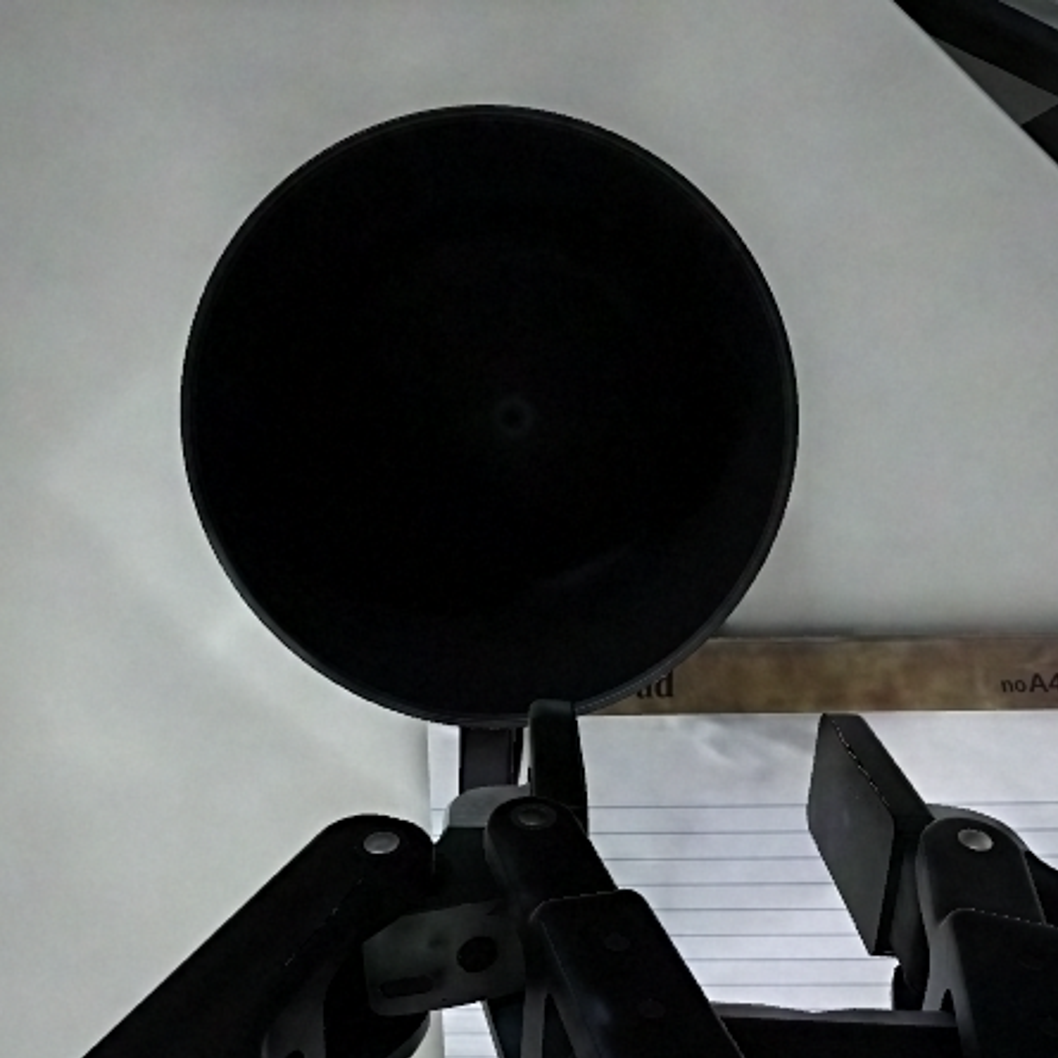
From the image, the width of the black cup is estimated at 0.130 m.
